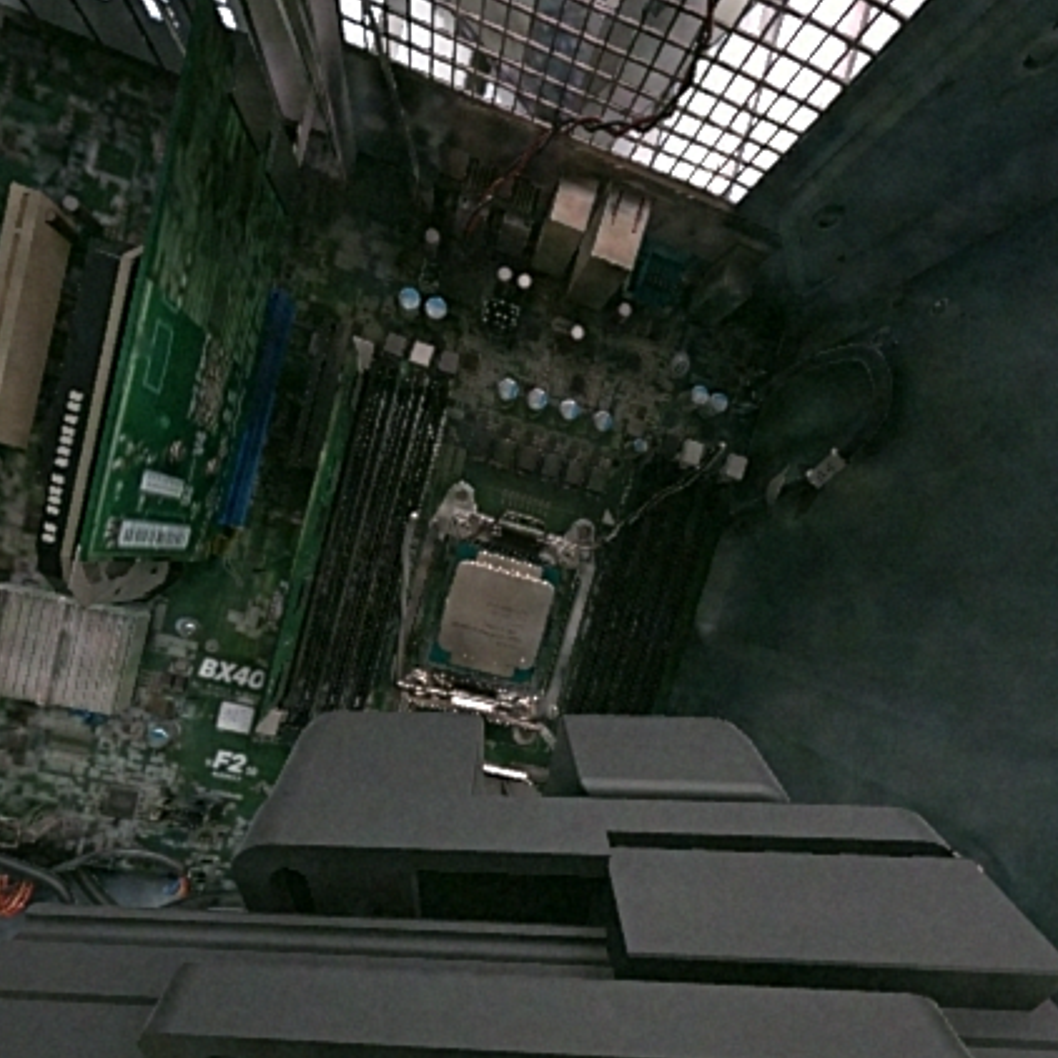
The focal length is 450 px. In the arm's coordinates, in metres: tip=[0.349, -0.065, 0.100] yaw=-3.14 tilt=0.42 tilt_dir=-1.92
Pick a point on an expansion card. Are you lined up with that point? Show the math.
Expansion card: pixel (134, 472)
Going straight down, the gripper lands at: (481, 724)
Error right in the image ≈ -0.103 m
Error up in the image ≈ 0.098 m
Image right, in the arm's axes = (cos(yaw), sin(yaw)) = (cos(-3.14), sin(-3.14)) = (-1.000, -0.002)
Image up, in the arm's axes = (-sin(yaw), cos(yaw)) = (0.002, -1.000)
Move = error right * image right + error up * image up = -0.103 * (-1.000, -0.002) + 0.098 * (0.002, -1.000) = (0.103, -0.098) m
New position = tip + move = (0.349, -0.065) + (0.103, -0.098) = (0.452, -0.163) m
Length of the move = sqrt(0.103^2 + (-0.098)^2) = 0.142 m
Lined up (within 0.02 m)? 0.142 >= 0.02, so no
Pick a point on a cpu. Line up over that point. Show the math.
Cpu: pixel (485, 605)
Going straight down, the gripper lands at: (481, 724)
Error right in the image ≈ 0.000 m
Error up in the image ≈ 0.055 m
Image right, in the arm's axes = (cos(yaw), sin(yaw)) = (cos(-3.14), sin(-3.14)) = (-1.000, -0.002)
Image up, in the arm's axes = (-sin(yaw), cos(yaw)) = (0.002, -1.000)
Move = error right * image right + error up * image up = 0.000 * (-1.000, -0.002) + 0.055 * (0.002, -1.000) = (0.000, -0.055) m
New position = tip + move = (0.349, -0.065) + (0.000, -0.055) = (0.349, -0.120) m
Length of the move = sqrt(0.000^2 + (-0.055)^2) = 0.055 m
Already lined up (within 0.02 m)? 0.055 >= 0.02, so no
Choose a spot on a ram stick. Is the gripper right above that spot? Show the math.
Ram stick: pixel (354, 379)
Going straight down, the gripper lands at: (481, 724)
Error right in the image ≈ -0.050 m
Error up in the image ≈ 0.138 m
Image right, in the arm's axes = (cos(yaw), sin(yaw)) = (cos(-3.14), sin(-3.14)) = (-1.000, -0.002)
Image up, in the arm's axes = (-sin(yaw), cos(yaw)) = (0.002, -1.000)
Move = error right * image right + error up * image up = -0.050 * (-1.000, -0.002) + 0.138 * (0.002, -1.000) = (0.050, -0.138) m
New position = tip + move = (0.349, -0.065) + (0.050, -0.138) = (0.399, -0.203) m
Length of the move = sqrt(0.050^2 + (-0.138)^2) = 0.147 m
Lined up (within 0.02 m)? 0.147 >= 0.02, so no
